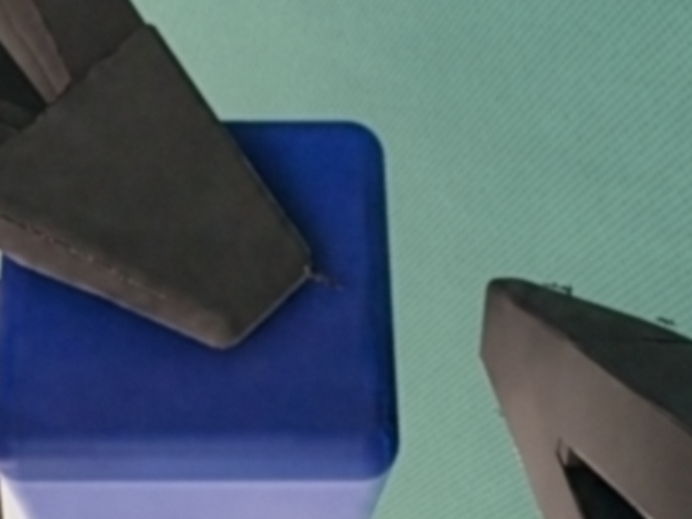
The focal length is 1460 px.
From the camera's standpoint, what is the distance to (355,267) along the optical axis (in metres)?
0.149

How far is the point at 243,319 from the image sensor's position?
0.140 meters

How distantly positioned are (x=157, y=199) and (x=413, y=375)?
180mm

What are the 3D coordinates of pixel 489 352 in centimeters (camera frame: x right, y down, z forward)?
(1.6, 1.0, 16.7)

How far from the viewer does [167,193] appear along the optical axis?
13.9 centimetres

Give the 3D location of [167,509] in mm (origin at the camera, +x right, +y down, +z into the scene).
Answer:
(-19, 26, 153)

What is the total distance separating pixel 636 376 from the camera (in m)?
0.129

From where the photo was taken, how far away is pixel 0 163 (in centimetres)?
13.4

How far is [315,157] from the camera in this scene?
0.502 feet

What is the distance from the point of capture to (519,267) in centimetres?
27.0

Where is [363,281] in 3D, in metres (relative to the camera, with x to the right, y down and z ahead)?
(0.002, 0.002, 0.148)

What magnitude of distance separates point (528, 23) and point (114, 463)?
0.451 feet

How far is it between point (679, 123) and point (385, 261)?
0.089 meters

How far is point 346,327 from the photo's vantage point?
0.480 ft

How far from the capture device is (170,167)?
0.139 metres

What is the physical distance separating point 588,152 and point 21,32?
12.4 centimetres
